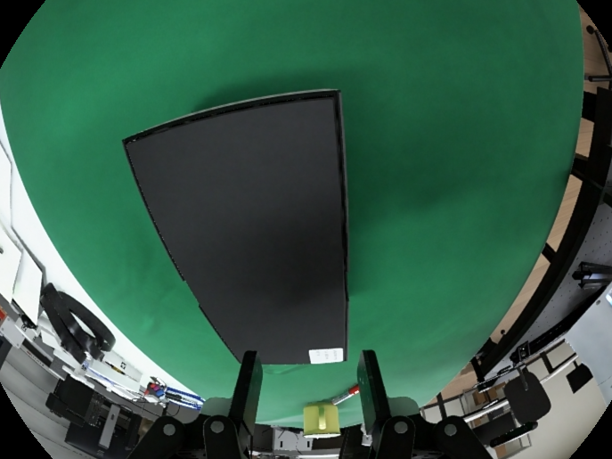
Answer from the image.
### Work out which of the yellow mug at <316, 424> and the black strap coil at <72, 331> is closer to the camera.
the black strap coil

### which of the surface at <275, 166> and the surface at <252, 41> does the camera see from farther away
the surface at <252, 41>

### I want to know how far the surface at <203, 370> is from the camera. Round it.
39 centimeters

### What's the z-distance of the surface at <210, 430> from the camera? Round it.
6 centimeters

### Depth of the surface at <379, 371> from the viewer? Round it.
9 centimeters

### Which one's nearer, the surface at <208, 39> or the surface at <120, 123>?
the surface at <208, 39>

